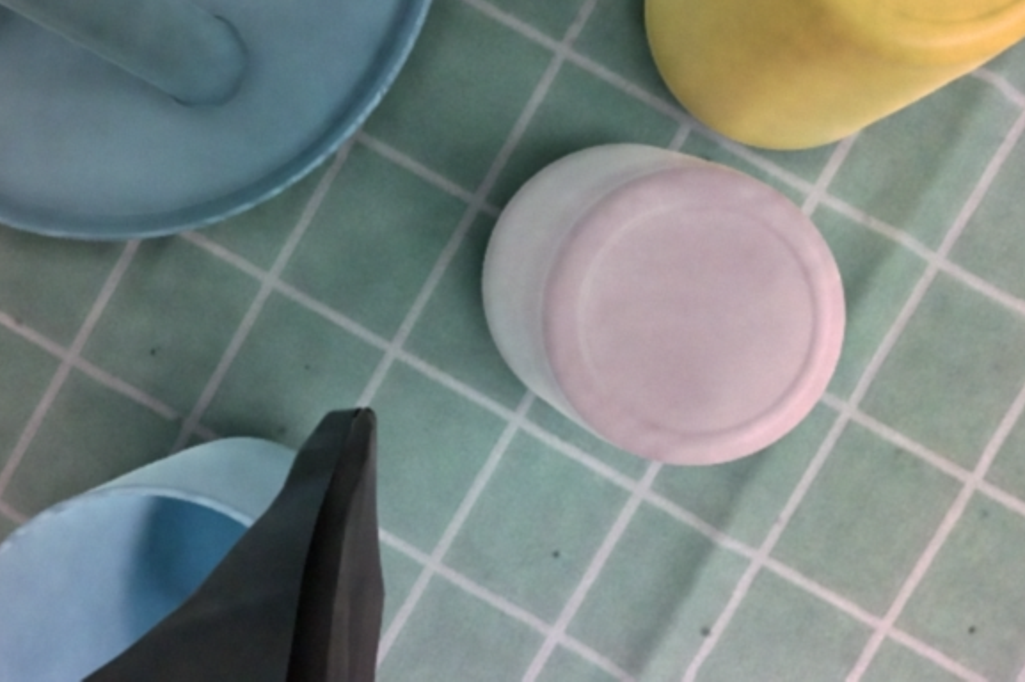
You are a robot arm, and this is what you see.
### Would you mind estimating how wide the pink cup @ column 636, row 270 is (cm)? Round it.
6cm

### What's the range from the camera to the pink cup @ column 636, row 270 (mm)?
Close to 168mm.

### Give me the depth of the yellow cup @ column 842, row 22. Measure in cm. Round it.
Its depth is about 17cm.

